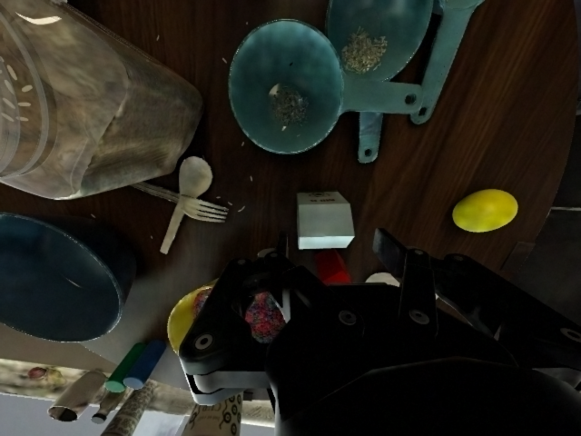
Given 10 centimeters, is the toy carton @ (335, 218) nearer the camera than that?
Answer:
no
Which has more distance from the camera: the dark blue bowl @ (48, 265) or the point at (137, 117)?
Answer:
dark blue bowl @ (48, 265)
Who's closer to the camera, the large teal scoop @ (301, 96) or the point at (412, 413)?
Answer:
point at (412, 413)
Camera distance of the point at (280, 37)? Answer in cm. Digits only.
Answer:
15.7
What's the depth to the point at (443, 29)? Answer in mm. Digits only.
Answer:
164
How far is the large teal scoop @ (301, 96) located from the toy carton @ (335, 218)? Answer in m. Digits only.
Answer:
0.131
